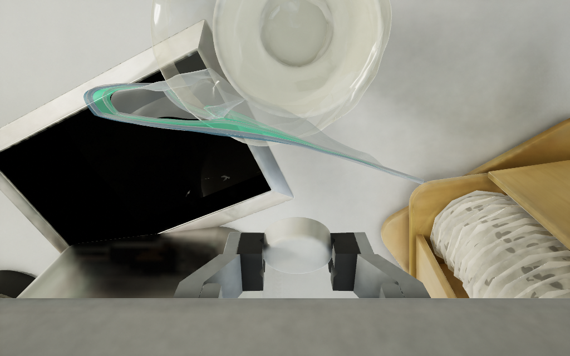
Along the tool axis, the container at [327, 35] sits beyond the tool tip by 142 mm.
The left/right displacement of the container at [327, 35] relative to the tool tip is 26 mm to the right.
In the wrist camera frame, the gripper points at the container at [327, 35] by going up.
